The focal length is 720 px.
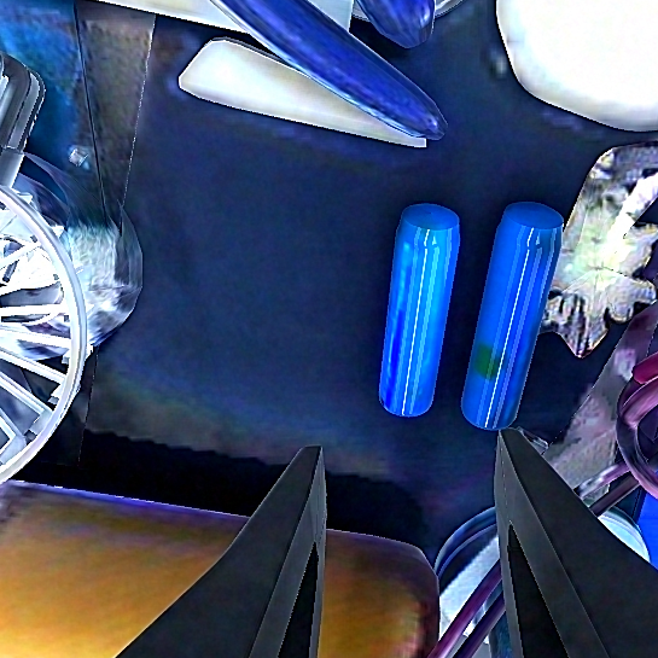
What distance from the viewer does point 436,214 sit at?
148 millimetres

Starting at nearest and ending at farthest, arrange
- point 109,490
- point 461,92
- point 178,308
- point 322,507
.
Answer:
point 322,507
point 461,92
point 178,308
point 109,490

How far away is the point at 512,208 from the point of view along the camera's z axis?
5.75 inches

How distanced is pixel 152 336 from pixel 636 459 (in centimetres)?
11.8

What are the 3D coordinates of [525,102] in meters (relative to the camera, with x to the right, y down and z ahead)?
(0.040, -0.046, 0.140)

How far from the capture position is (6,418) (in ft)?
0.49

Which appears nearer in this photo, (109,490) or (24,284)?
(24,284)

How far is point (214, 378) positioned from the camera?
0.622 feet

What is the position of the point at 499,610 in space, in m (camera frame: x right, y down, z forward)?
(0.037, 0.061, 0.155)

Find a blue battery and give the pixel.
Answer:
(525, 280)

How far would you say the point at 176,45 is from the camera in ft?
0.46

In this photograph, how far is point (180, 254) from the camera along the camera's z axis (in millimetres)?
169

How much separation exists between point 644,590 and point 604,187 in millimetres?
100

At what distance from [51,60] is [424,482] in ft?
0.46

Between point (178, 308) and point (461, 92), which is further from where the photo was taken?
point (178, 308)

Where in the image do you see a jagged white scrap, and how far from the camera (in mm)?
(594, 227), 151 mm

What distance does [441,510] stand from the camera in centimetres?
21.2

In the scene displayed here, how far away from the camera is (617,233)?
0.15 meters

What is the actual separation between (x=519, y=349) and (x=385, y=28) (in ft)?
0.25
